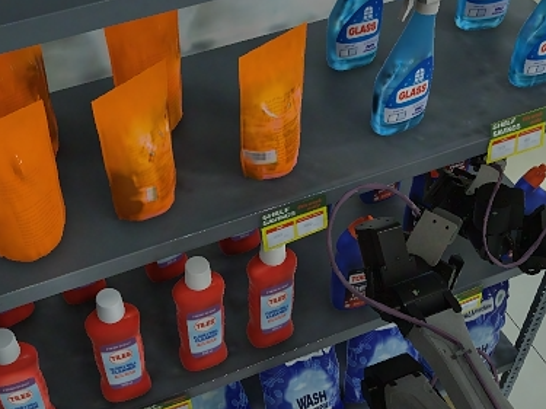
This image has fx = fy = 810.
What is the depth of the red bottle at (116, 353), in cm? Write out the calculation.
Actual span ≈ 7.8 cm
Opposite edges: (94, 358), (144, 348)
Span in pixels = sqrt((144 - 94)^2 + (358 - 348)^2) = 51 px
Distance = focal length * actual span / span in pixels = 810 * 7.8 / 51 = 123.9 cm
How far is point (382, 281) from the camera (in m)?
1.10
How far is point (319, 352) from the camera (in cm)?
160.5
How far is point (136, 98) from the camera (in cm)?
101.2
